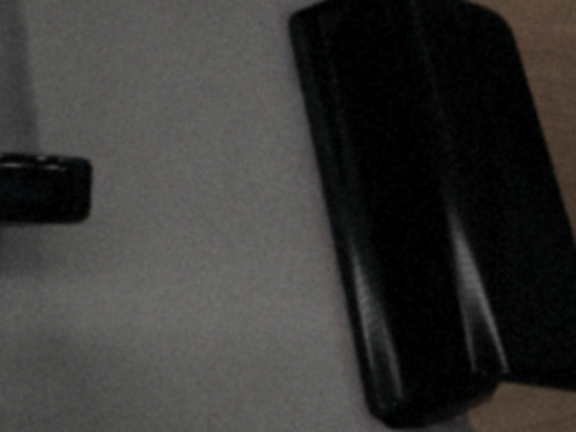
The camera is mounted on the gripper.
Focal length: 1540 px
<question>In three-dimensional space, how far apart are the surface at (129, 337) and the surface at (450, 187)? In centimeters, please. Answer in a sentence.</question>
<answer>My estimate is 5.0cm.</answer>
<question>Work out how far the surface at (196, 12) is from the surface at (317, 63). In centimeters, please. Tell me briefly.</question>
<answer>2.0cm</answer>
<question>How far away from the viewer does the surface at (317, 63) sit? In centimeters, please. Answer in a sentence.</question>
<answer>It's 23.3cm away.</answer>
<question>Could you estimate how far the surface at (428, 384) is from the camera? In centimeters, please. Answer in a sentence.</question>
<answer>I'd estimate 20.6cm.</answer>
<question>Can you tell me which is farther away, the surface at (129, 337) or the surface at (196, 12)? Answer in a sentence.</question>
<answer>The surface at (196, 12) is the more distant one.</answer>
